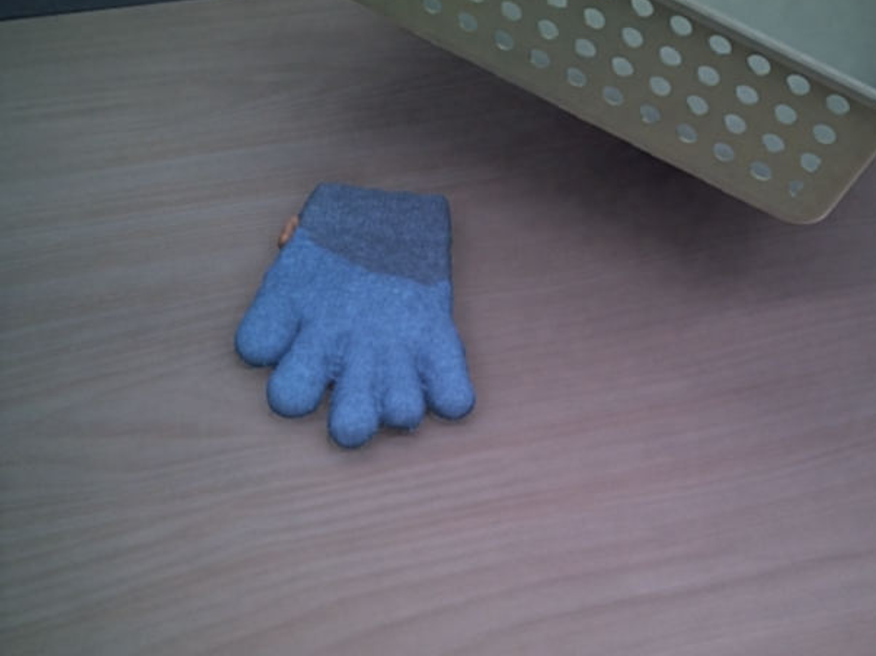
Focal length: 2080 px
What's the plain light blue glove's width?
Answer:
about 8.2 centimeters
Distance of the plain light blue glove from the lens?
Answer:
about 75.8 centimeters
